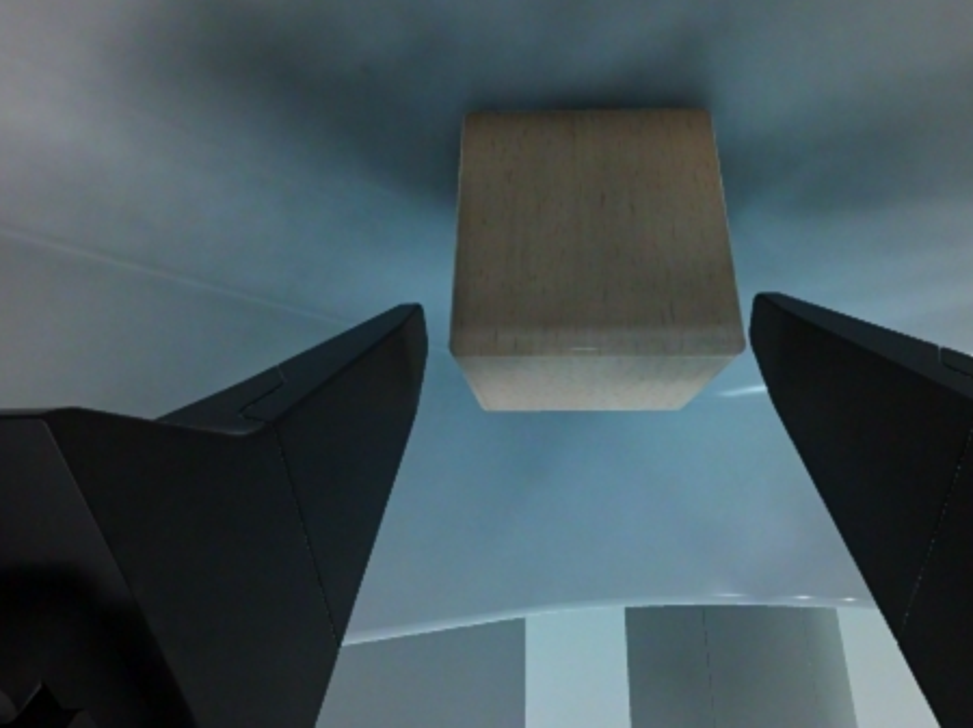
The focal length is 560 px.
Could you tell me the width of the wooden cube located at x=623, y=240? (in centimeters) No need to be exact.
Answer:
4
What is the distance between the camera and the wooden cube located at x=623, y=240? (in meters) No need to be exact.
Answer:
0.09
